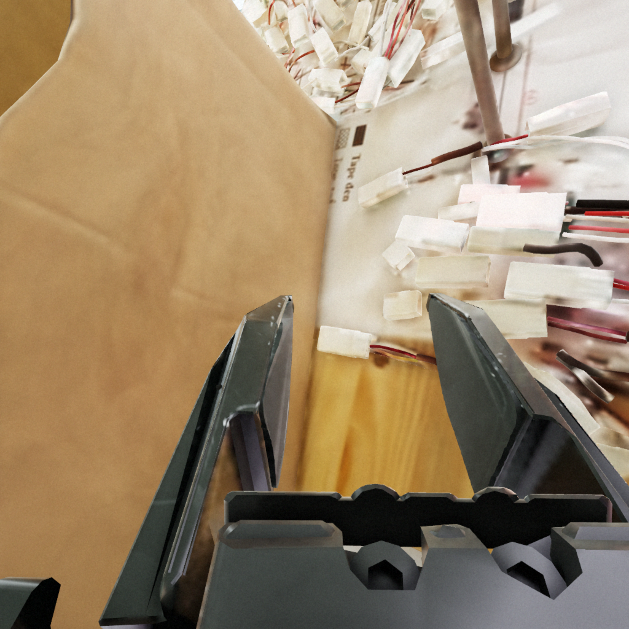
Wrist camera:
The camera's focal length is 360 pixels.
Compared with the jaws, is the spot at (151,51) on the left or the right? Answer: Left.
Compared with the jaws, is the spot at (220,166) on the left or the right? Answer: Left.
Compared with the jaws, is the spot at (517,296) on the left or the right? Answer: Right.
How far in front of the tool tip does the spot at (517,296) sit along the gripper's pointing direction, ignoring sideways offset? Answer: About 24 millimetres.
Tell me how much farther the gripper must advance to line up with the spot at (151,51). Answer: About 91 millimetres.
